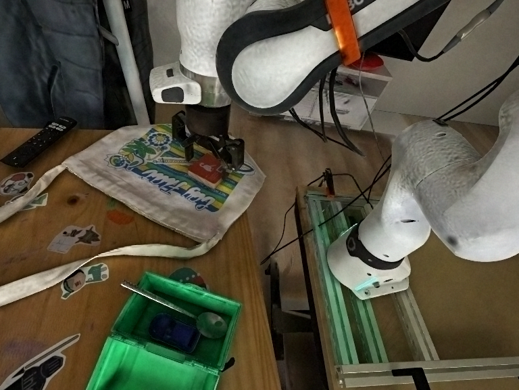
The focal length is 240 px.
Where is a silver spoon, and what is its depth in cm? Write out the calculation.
Position in the image: (208, 321)
Opposite edges: (122, 280), (226, 333)
Apparent size = √((226 - 122)² + (333 - 280)²) = 117 px
True size ≈ 16.2 cm
Distance from the camera = focal length · true size / apparent size = 240 · 16.2 / 117 = 33.2 cm
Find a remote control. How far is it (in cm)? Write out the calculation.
Position in the image: (44, 137)
Opposite edges: (9, 165), (73, 119)
Apparent size = √((73 - 9)² + (165 - 119)²) = 79 px
True size ≈ 15.5 cm
Distance from the camera = focal length · true size / apparent size = 240 · 15.5 / 79 = 47.1 cm
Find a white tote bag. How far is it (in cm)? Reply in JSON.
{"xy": [141, 183], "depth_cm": 48.5}
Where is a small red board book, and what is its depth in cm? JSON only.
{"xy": [203, 167], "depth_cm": 51.5}
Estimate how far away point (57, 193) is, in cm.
44.5
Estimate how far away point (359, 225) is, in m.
0.556
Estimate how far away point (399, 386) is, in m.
0.541
